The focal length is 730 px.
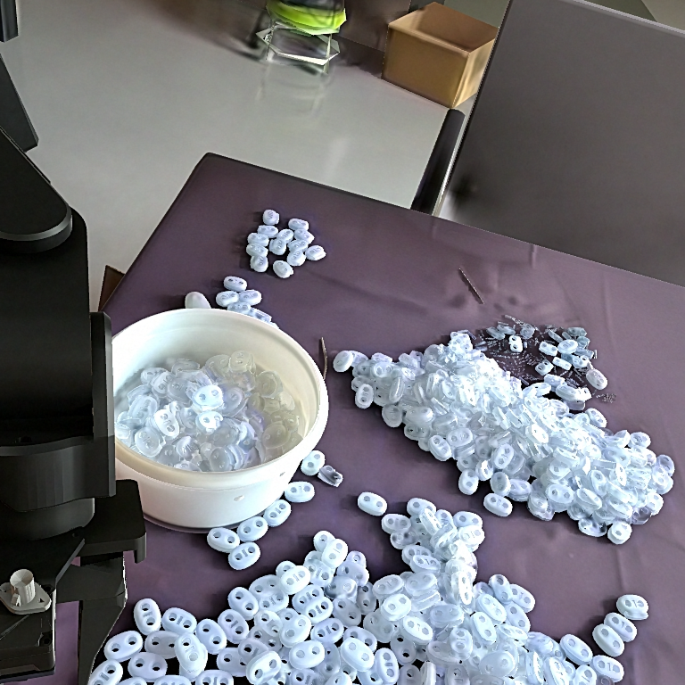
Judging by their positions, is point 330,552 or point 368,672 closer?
point 368,672

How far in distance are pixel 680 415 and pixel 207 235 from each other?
51.4 centimetres

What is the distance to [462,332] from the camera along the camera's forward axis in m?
0.73

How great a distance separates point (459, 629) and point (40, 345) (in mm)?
326

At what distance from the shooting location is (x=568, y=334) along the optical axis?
775 millimetres

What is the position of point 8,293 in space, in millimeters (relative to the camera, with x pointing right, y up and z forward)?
(-145, 21, 316)

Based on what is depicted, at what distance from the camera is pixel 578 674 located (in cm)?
48.2

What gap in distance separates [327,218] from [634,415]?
1.294 feet

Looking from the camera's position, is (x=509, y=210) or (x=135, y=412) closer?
(x=135, y=412)

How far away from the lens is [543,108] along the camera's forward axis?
3.839 ft

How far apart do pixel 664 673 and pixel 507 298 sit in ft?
1.34

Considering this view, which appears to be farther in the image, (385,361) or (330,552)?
(385,361)

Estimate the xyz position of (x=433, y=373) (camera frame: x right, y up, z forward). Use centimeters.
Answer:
(7.9, -2.7, 62.9)

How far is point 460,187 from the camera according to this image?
126.6cm

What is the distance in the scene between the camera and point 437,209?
130.1 centimetres

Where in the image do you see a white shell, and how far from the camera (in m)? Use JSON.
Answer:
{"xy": [299, 490], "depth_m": 0.546}

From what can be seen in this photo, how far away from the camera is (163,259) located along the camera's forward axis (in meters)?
0.72

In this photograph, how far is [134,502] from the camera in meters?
0.37
